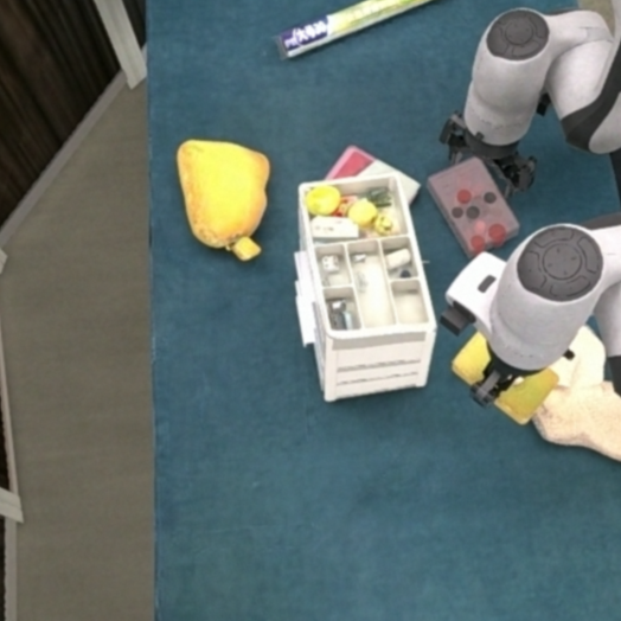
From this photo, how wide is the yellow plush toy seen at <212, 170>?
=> 11.7 centimeters
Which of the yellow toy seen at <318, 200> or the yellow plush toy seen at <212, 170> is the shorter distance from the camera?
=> The yellow toy
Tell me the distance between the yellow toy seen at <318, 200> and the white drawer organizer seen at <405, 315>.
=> 17.2 centimeters
